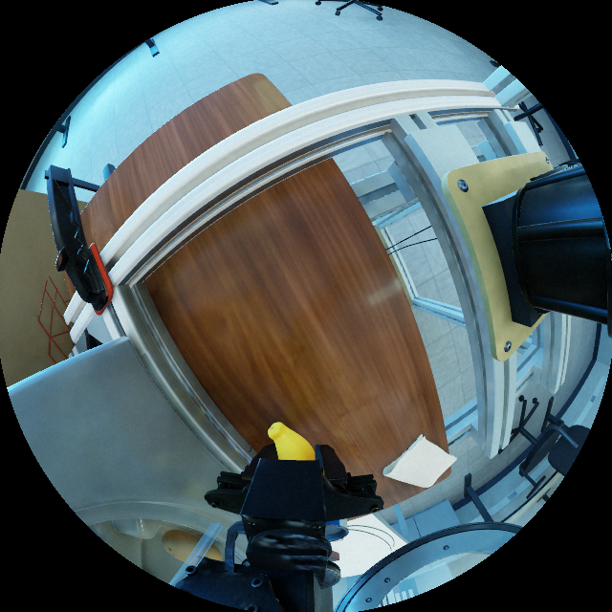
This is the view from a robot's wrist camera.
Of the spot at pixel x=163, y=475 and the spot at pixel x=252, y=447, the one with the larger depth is the spot at pixel x=252, y=447.
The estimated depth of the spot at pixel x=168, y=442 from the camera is 4.5 in.
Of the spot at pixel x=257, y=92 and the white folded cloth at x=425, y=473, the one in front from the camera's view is the spot at pixel x=257, y=92.
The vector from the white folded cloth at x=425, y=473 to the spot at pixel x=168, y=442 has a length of 12.1 in.
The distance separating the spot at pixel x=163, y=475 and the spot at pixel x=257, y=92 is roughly 13.1 in.
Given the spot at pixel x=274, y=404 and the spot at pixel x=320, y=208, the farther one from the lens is the spot at pixel x=274, y=404.
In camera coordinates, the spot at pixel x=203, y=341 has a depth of 6.8 in.
